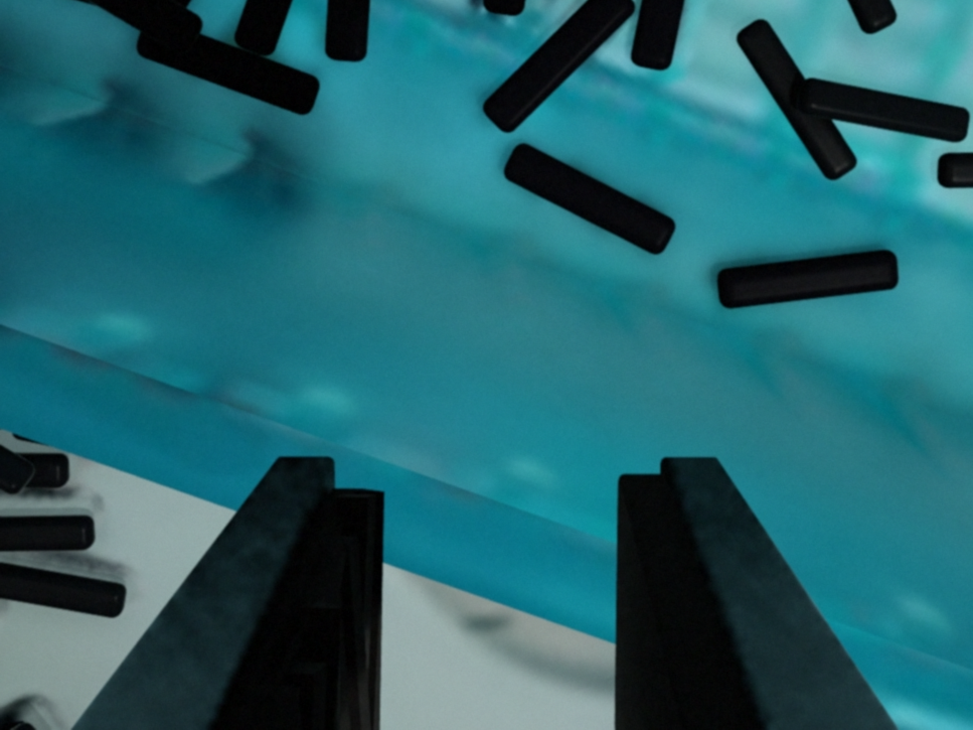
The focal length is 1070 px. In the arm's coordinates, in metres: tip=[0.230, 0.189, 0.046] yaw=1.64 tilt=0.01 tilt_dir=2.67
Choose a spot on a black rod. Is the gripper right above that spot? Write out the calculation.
Black rod: pixel (776, 69)
Where the gripper would land: (502, 408)
Error right in the picture ≈ 0.040 m
Error up in the picture ≈ 0.036 m
Picture right, in the arm's axes = (cos(yaw), sin(yaw)) = (cos(1.64), sin(1.64)) = (-0.069, 0.998)
Picture up, in the arm's axes = (-sin(yaw), cos(yaw)) = (-0.998, -0.069)
Move = error right · picture right + error up · picture up = 0.040 · (-0.069, 0.998) + 0.036 · (-0.998, -0.069) = (-0.039, 0.037) m
Goal = tip + move = (0.230, 0.189) + (-0.039, 0.037) = (0.191, 0.226) m
Distance to move = √((-0.039)² + 0.037²) = 0.054 m
Lined up (within 0.02 m)? 0.054 ≥ 0.02, so no
